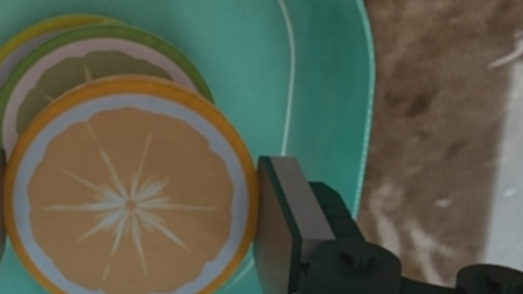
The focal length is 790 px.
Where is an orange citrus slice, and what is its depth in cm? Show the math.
Location: (181, 176)
Edge pixels: (2, 196), (258, 196)
Apparent span = 258 − 2 = 256 px
Physical span ≈ 4.9 cm
Distance from the camera = focal length × physical span ÷ apparent span = 790 × 4.9 ÷ 256 = 15.1 cm
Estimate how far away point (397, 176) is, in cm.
19.8
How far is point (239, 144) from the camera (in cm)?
14.9
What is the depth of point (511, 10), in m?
0.187
